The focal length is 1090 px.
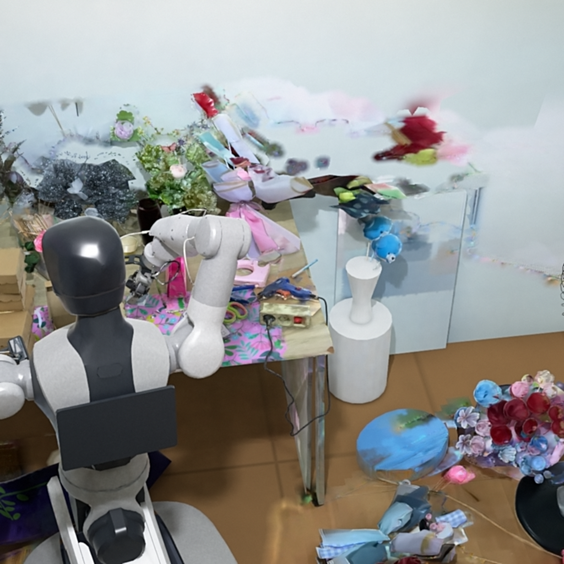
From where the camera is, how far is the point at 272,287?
10.590 ft

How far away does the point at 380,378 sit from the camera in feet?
12.901

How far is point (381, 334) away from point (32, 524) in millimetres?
1315

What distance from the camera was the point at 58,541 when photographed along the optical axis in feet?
10.218

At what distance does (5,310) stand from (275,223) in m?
0.863

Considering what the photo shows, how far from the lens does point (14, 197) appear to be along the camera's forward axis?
330.7cm

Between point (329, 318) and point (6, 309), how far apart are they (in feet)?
4.140

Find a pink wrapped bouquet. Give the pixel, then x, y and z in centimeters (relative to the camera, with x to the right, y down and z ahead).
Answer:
[277, 238], at (-1.4, -13.4, 335.3)

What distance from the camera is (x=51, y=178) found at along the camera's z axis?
10.689ft

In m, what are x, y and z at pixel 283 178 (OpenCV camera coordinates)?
(0.004, -0.307, 3.227)

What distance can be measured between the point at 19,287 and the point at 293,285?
82.0 centimetres

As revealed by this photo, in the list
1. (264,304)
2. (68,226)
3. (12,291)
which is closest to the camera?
(68,226)

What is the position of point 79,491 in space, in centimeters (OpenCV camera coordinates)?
(-50.8, 52.3, 273.2)

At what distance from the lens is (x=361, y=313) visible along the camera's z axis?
3.786m

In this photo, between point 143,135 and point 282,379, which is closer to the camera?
point 282,379

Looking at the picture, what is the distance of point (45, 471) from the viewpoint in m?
3.600

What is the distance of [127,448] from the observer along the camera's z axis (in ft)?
8.257

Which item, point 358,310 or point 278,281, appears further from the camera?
point 358,310
